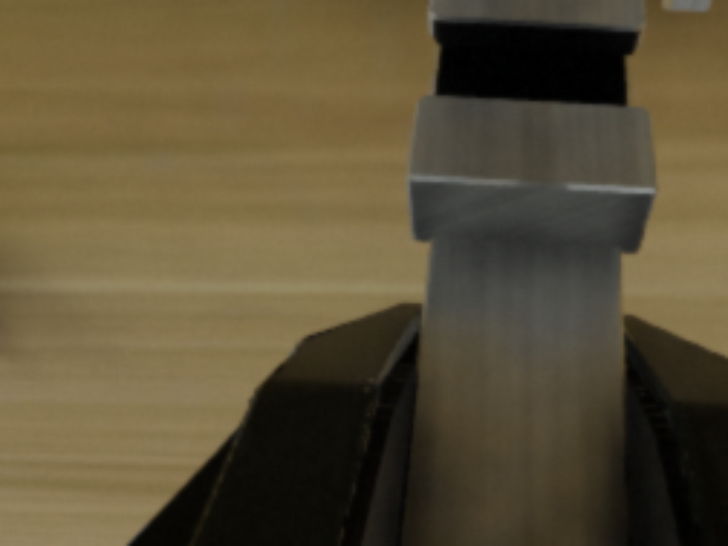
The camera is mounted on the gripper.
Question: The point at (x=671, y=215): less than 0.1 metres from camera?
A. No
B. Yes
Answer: A

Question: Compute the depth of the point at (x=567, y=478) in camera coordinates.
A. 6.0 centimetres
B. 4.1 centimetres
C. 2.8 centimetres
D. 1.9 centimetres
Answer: A

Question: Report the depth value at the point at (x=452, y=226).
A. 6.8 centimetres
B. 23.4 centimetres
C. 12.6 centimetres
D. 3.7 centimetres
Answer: A

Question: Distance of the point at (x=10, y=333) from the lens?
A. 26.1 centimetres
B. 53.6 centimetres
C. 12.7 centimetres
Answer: A

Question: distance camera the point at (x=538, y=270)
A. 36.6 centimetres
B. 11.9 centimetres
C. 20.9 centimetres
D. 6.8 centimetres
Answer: D

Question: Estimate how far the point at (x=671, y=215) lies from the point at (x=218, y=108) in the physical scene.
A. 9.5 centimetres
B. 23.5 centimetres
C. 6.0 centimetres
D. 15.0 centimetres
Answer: A

